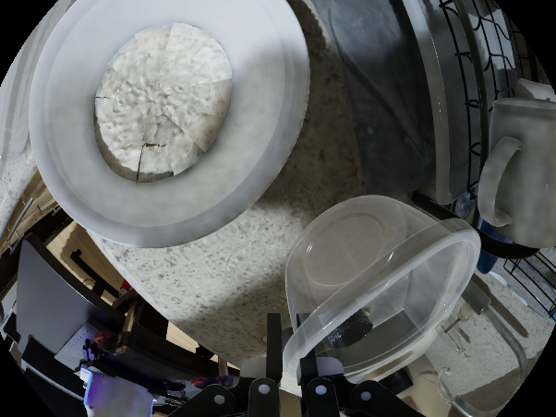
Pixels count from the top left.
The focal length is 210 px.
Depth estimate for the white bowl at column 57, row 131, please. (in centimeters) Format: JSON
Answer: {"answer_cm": 6}
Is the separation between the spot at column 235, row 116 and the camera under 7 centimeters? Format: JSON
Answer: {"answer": false}
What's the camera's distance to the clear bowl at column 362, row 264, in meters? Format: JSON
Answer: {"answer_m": 0.08}
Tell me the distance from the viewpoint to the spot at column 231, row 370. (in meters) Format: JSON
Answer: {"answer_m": 0.34}
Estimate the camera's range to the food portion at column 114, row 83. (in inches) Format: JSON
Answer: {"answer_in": 3}
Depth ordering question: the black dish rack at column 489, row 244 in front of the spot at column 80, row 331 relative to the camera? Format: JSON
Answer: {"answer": true}
